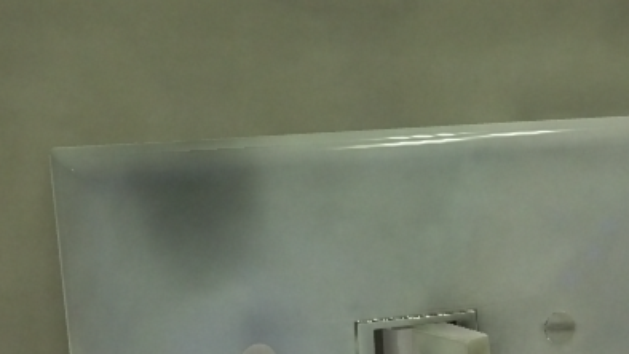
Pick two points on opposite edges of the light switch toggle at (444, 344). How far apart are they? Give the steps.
Real size ≈ 2.1 cm
Endpoints: (383, 338), (489, 350)
Size in the image = √((489 − 383)² + (350 − 338)²) = 107 px
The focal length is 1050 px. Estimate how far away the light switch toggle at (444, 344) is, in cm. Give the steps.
Depth = focal length × real size ÷ size in the image = 1050 × 2.1 ÷ 107 = 20.6 cm
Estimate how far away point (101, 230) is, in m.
0.18
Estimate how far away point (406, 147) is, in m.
0.20
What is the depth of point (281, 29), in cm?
19.0
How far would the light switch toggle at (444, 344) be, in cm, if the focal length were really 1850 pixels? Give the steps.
Depth = focal length × real size ÷ size in the image = 1850 × 2.1 ÷ 107 = 36.3 cm
